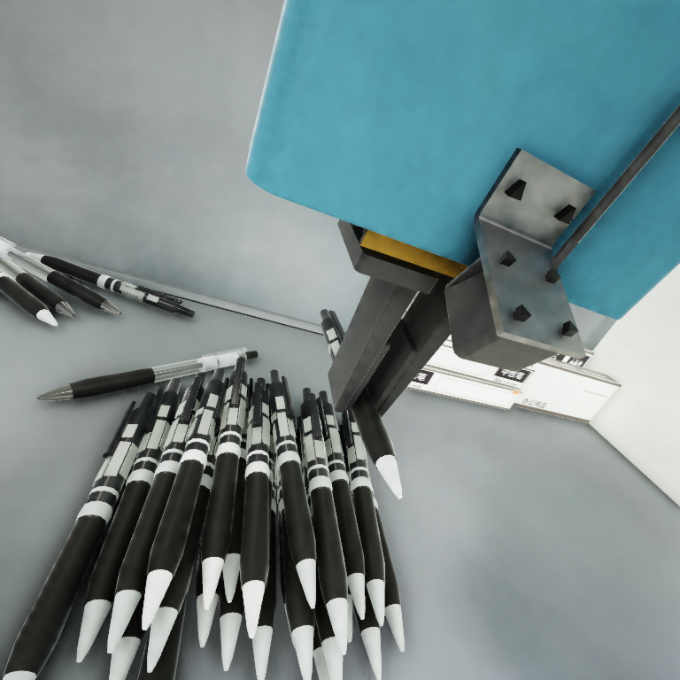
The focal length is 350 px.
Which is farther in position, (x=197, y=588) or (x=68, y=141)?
(x=68, y=141)

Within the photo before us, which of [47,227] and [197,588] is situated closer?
[197,588]

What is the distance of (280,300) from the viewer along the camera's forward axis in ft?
1.252

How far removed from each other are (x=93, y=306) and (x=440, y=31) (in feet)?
0.972

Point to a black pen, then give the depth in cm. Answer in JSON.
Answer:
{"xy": [378, 443], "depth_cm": 13.4}

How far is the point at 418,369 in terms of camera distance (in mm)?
147

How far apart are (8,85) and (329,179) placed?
1.104 ft

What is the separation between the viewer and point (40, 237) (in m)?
0.314

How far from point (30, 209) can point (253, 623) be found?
36.3 centimetres

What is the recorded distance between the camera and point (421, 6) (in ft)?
0.215

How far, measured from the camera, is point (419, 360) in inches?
5.66

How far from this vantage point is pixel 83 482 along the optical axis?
6.29 inches

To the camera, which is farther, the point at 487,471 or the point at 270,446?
the point at 487,471

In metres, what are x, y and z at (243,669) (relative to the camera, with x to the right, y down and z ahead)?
(-0.034, 0.116, 0.125)

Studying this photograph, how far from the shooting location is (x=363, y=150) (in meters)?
0.080

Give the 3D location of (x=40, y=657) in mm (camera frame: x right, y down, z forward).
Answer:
(-87, 93, 104)

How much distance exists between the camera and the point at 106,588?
12.2 cm

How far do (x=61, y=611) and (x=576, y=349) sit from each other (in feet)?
0.560
